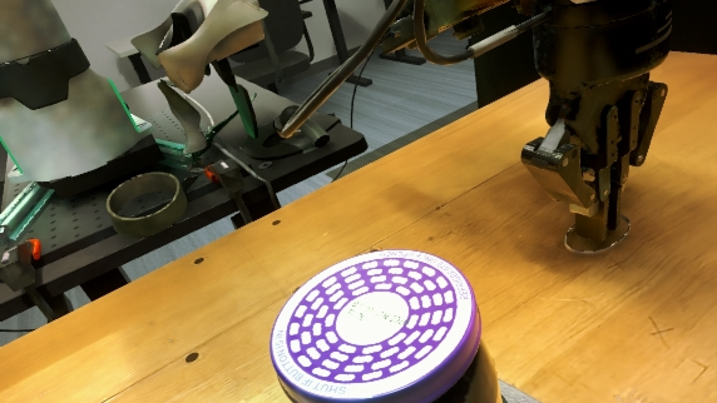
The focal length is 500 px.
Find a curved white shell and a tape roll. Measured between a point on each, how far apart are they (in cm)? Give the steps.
Curved white shell: pixel (187, 49), depth ≈ 56.7 cm
Tape roll: pixel (151, 223), depth ≈ 56.1 cm
Difference across the image ≈ 20.2 cm
Depth difference = 56.7 - 56.1 = 0.6 cm
Distance = √(difference across the image² + depth difference²) = √(20.2² + 0.6²) = 20.2 cm
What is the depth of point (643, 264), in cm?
34.2
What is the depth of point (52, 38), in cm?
58.8
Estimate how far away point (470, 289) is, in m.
0.154
